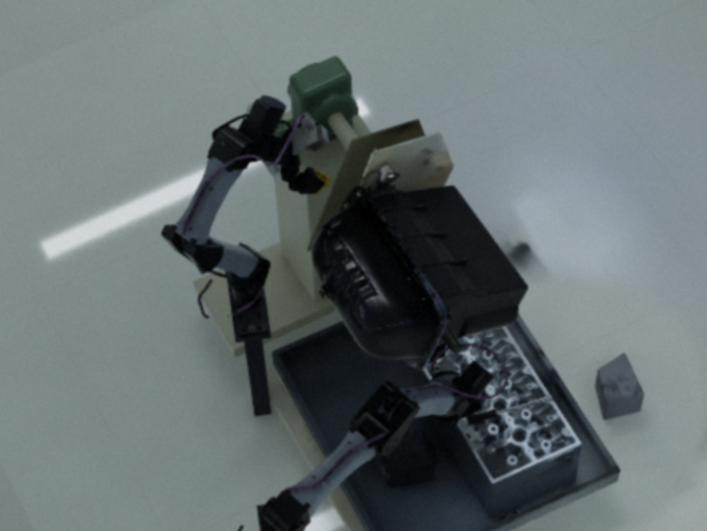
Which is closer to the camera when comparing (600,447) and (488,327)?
(488,327)

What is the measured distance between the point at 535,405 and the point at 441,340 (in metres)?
0.560

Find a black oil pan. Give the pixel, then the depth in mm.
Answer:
(348, 274), 4004 mm

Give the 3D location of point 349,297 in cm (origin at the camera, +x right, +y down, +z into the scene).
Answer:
(-0.8, 6.4, 398.5)

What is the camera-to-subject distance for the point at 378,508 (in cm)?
463.1

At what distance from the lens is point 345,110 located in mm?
4390

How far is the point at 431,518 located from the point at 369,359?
450 mm

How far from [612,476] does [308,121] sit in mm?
1182

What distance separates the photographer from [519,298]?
4164mm

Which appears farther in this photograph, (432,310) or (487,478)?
(487,478)

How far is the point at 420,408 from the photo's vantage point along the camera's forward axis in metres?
4.156

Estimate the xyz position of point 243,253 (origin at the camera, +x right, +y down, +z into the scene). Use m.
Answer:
(-0.236, -0.026, 4.282)

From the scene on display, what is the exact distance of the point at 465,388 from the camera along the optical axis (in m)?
4.336

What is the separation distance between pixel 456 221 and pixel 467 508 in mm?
782

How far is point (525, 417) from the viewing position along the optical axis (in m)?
4.552

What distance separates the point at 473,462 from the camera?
4532 mm

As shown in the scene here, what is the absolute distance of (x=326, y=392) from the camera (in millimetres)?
4805
